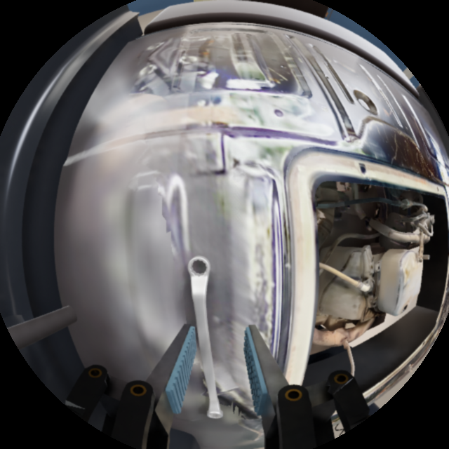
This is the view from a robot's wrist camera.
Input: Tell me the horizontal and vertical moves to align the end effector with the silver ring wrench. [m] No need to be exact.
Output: left: 0.02 metres, then up: 0.03 metres
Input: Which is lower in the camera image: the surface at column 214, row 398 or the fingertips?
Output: the surface at column 214, row 398
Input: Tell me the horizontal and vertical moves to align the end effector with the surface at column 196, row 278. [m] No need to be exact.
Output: left: 0.02 metres, then up: 0.04 metres
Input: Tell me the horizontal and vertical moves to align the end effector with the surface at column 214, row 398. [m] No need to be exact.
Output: left: 0.01 metres, then down: 0.13 metres
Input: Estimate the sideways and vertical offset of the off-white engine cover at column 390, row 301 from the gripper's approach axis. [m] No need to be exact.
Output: right: 0.39 metres, then down: 0.09 metres
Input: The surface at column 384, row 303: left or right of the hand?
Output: right
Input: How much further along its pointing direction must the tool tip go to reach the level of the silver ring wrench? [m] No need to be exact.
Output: 0.03 metres
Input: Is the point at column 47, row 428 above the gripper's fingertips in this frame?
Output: no
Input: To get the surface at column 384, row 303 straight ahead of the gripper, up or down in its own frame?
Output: down
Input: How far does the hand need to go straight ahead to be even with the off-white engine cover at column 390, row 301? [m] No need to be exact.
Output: 0.13 metres
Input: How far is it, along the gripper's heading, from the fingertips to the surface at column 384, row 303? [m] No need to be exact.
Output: 0.15 metres
